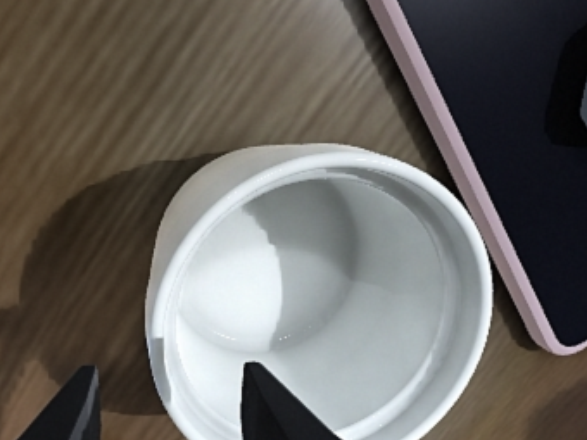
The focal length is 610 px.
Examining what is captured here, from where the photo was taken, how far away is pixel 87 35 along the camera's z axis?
0.565 feet

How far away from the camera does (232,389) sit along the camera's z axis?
7.07 inches

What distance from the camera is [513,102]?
20.6 centimetres

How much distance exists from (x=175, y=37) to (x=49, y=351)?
0.353ft

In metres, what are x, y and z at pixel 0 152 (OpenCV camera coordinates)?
(-0.087, -0.021, 0.172)

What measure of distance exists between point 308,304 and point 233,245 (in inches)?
1.34

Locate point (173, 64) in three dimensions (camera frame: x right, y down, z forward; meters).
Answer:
(-0.036, -0.046, 0.182)

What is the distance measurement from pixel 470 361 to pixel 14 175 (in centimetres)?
13.6

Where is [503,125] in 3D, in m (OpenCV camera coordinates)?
(0.061, -0.028, 0.207)

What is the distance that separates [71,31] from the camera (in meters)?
0.171

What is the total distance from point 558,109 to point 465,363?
9.2cm

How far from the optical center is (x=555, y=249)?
0.738 feet

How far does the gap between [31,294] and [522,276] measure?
0.535 ft

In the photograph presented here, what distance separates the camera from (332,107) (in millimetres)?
201

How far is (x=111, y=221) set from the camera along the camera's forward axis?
0.187 metres

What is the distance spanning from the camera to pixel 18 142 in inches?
6.80

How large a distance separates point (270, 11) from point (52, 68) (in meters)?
0.065

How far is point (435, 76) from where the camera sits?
0.196 meters
